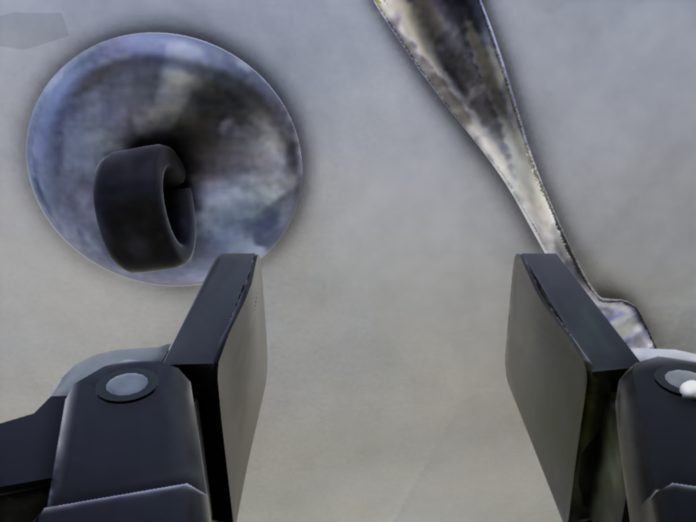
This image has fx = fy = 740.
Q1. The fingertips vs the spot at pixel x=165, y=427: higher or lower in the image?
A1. The fingertips are higher in the image.

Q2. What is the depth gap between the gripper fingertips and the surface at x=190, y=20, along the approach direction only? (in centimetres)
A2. Approx. 10.3 cm.

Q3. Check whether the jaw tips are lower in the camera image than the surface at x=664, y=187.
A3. Yes.

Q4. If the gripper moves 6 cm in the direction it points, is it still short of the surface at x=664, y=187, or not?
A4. Yes

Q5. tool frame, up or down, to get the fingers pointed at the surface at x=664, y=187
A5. Move the gripper down.

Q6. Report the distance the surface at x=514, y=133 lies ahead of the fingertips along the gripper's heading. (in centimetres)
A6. Estimated 9.9 cm.

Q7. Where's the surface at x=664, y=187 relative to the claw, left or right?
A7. I'm going with right.

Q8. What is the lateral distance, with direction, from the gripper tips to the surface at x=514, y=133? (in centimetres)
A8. From here, 4.1 cm to the right.

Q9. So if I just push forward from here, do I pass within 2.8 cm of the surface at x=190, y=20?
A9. No

